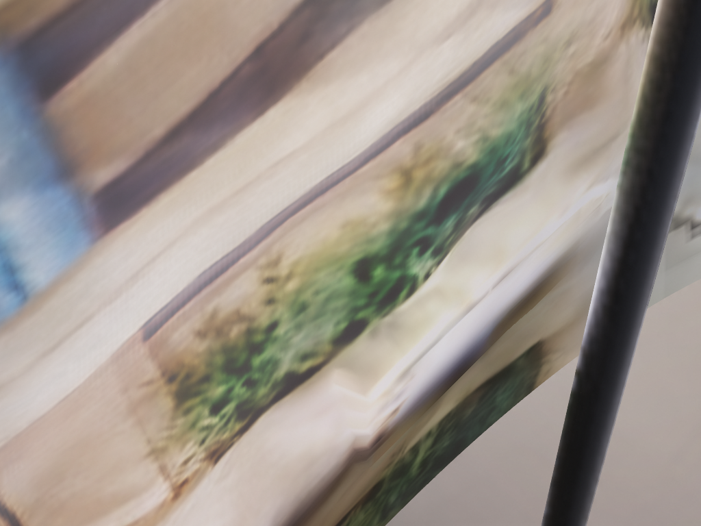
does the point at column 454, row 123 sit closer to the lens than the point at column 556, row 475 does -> Yes.
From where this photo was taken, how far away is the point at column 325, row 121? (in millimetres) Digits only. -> 651
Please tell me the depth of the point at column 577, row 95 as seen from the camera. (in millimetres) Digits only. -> 831
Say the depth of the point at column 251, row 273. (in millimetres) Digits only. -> 720
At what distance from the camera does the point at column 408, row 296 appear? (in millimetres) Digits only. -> 818
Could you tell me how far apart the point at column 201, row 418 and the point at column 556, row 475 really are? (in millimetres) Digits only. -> 268
